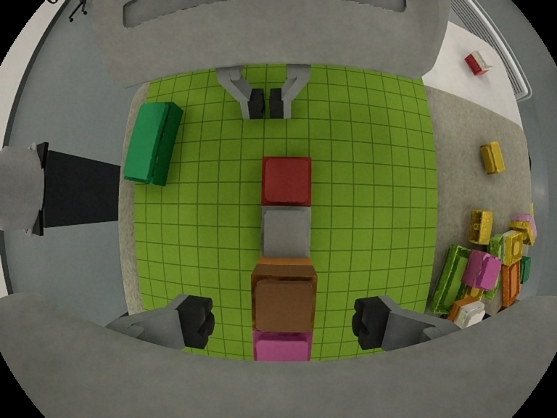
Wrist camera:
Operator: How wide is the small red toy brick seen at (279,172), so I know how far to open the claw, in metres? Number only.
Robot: 0.031
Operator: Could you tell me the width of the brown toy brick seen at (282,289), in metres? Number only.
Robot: 0.032
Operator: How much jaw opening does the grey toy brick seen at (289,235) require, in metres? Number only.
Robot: 0.031
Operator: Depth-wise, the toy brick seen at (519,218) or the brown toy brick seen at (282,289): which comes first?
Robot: brown toy brick
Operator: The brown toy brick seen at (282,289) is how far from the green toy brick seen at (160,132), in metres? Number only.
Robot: 0.133
